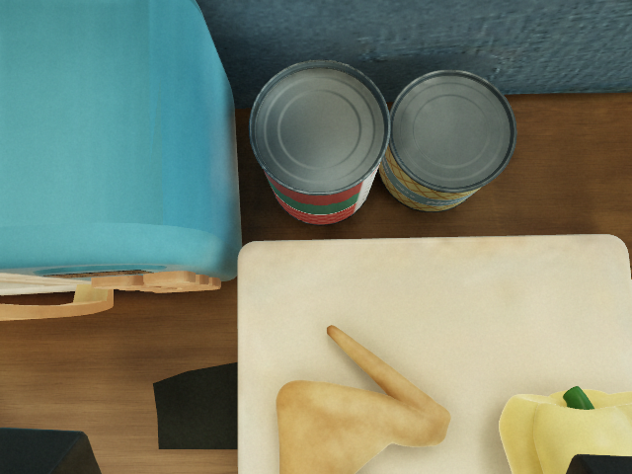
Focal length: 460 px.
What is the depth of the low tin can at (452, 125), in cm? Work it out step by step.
Physical size: about 7.7 cm
Edge pixels: (435, 212), (464, 71)
Apparent size = sqrt((464 - 435)^2 + (212 - 71)^2) = 144 px
Distance from the camera = focal length * physical size / apparent size = 460 * 7.7 / 144 = 24.6 cm
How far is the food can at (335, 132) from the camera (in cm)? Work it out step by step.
Physical size: about 6.2 cm
Edge pixels: (262, 169), (387, 108)
Apparent size = sqrt((387 - 262)^2 + (169 - 108)^2) = 139 px
Distance from the camera = focal length * physical size / apparent size = 460 * 6.2 / 139 = 20.5 cm
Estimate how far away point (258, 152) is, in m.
0.21
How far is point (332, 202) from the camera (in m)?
0.22
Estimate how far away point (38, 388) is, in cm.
27.2
